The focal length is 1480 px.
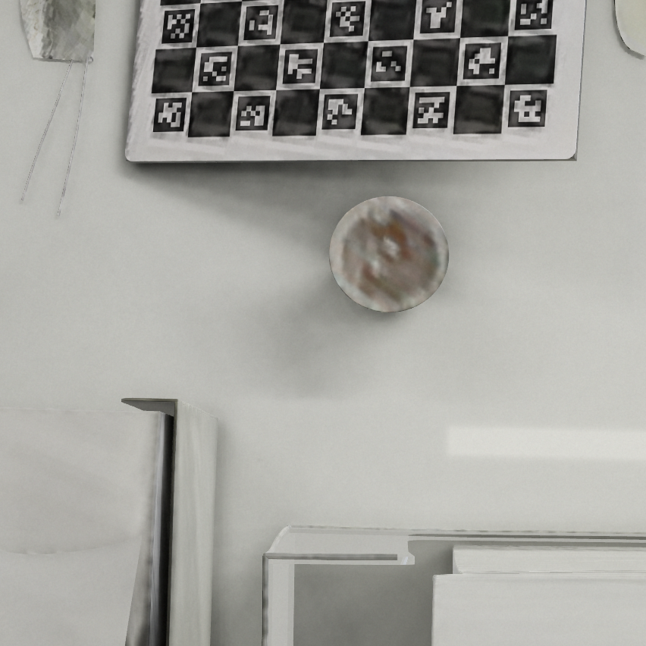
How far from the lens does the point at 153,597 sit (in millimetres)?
520

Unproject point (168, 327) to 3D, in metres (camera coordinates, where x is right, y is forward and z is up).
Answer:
(-0.067, 0.648, -0.002)

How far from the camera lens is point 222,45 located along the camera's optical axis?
0.639 metres

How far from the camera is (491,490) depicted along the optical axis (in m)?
0.633

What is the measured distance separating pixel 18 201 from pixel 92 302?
57 mm

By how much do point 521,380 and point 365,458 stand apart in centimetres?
7.5

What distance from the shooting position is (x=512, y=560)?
1.902ft

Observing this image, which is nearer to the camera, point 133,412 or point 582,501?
point 133,412

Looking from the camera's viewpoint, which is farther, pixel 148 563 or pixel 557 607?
pixel 148 563

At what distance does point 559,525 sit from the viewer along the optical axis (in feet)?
2.068

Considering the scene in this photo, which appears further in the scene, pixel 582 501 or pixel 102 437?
pixel 582 501

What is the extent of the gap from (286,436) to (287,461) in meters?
0.011

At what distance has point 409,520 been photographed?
2.079 ft

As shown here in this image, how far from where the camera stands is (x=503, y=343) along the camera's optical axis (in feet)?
2.100

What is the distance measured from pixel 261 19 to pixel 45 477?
226mm

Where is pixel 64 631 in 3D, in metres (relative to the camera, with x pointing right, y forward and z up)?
(-0.089, 0.508, -0.105)

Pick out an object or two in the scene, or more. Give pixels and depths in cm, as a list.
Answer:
- grey upright panel (191,428): 56.8 cm
- small round container (399,264): 60.0 cm

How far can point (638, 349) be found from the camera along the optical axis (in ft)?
2.090
